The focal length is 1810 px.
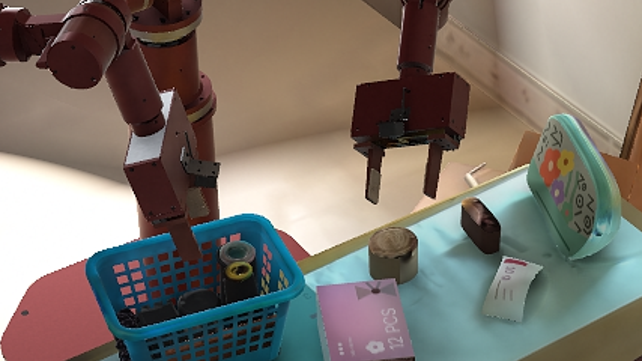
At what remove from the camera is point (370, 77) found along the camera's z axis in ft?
13.407

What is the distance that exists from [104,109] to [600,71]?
1108 millimetres

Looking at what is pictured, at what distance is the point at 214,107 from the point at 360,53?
1.477m

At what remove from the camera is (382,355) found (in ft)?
7.000

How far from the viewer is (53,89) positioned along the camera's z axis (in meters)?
4.077

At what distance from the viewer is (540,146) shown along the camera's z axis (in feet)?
8.028

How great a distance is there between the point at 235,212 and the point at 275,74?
52.1 centimetres

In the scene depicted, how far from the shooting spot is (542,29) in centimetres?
375.7

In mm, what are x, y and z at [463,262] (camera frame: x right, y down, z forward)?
(187, 107, 2370)

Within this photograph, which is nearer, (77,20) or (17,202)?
(77,20)

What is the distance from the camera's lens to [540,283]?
2.332 meters

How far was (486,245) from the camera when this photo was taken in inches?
93.50

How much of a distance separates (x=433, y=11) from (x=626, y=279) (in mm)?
424

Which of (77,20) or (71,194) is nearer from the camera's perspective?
(77,20)

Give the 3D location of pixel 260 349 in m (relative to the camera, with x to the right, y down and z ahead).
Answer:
(-0.073, 0.205, 2.193)

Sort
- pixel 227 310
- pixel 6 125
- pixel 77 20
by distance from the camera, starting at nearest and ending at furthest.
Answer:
pixel 77 20 < pixel 227 310 < pixel 6 125

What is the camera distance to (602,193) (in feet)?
7.541
